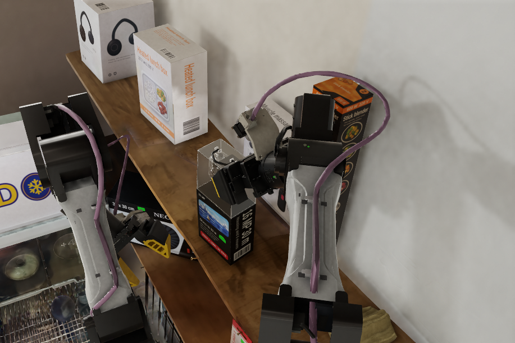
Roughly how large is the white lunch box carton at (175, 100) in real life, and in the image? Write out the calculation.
Physical span ≈ 29.6 cm
Edge pixels: (168, 23), (180, 143)
Apparent span = sqrt((180 - 168)^2 + (143 - 23)^2) = 121 px
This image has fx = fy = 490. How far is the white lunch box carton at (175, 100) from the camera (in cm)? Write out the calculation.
Depth = focal length * physical span / apparent span = 490 * 29.6 / 121 = 119.9 cm
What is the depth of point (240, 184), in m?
0.751
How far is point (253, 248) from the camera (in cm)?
98.2
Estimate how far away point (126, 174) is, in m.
1.437
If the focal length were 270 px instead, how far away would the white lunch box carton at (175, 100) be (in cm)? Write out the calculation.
Depth = focal length * physical span / apparent span = 270 * 29.6 / 121 = 66.0 cm
